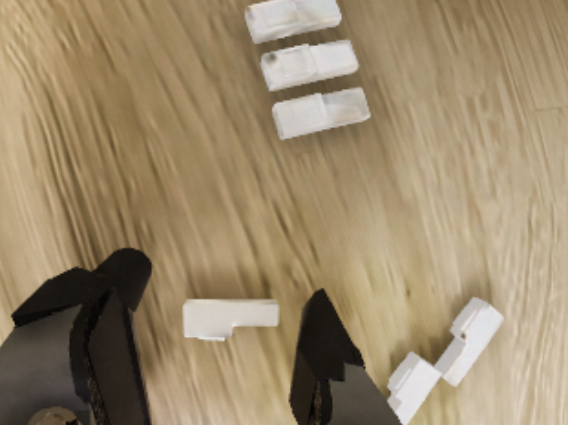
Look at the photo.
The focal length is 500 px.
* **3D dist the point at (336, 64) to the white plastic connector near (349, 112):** 14 mm
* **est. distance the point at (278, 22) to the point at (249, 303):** 77 mm
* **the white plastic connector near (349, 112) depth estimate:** 138 mm
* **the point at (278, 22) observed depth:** 132 mm
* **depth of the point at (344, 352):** 107 mm
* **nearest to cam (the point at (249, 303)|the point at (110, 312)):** The point at (110, 312)
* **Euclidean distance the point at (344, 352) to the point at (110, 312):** 51 mm
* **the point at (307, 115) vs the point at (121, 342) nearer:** The point at (121, 342)
